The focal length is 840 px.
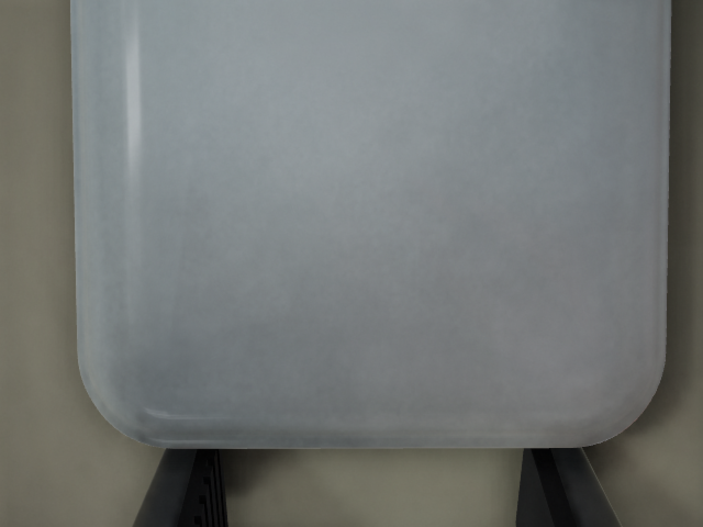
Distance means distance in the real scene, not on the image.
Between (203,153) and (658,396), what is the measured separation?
0.296 feet

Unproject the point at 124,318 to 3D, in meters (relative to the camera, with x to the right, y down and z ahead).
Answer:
(-0.033, 0.008, 0.122)

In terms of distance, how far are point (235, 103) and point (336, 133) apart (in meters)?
0.015

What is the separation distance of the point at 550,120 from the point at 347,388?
48 millimetres

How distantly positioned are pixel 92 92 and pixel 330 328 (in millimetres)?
48

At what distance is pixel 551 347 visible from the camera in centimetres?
12.2

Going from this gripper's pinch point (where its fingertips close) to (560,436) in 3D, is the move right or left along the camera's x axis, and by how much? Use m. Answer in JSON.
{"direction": "right", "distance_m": 0.028}

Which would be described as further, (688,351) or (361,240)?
(688,351)

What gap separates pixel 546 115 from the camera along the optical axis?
0.120m

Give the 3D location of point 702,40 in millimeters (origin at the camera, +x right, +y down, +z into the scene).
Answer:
(62, -39, 148)

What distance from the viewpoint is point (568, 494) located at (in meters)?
0.122

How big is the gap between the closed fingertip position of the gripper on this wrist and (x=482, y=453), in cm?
2.1

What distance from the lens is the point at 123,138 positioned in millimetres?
121

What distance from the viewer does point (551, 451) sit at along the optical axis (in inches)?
5.19

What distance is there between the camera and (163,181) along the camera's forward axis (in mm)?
120

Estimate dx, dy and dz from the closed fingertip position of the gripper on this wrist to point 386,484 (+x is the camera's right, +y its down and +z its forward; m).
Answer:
(0.003, 0.005, 0.006)

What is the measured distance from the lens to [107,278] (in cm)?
12.3

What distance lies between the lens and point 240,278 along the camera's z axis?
0.121m

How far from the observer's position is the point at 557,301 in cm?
12.1

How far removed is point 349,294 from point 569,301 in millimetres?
32

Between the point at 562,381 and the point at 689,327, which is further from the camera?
the point at 689,327

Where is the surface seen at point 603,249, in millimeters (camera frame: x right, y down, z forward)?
(36, -2, 121)

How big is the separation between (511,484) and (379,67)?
7.8 cm

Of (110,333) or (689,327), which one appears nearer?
(110,333)
